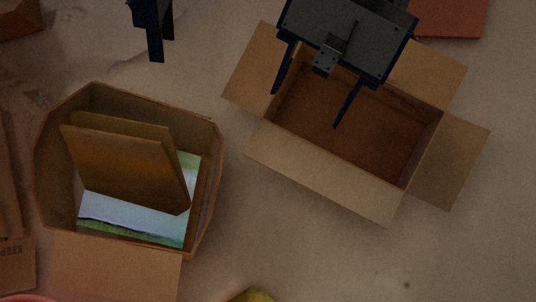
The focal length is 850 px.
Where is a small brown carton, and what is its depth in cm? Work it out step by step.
Position in the image: (151, 157)
Endpoints: (64, 140), (183, 174)
Span in pixels = sqrt((183 - 64)**2 + (174 - 140)**2) = 124 px
Real span ~ 24.5 cm
Depth = focal length * real span / span in pixels = 850 * 24.5 / 124 = 167.9 cm
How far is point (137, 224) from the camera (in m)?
1.82
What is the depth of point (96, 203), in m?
1.82
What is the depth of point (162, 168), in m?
1.68
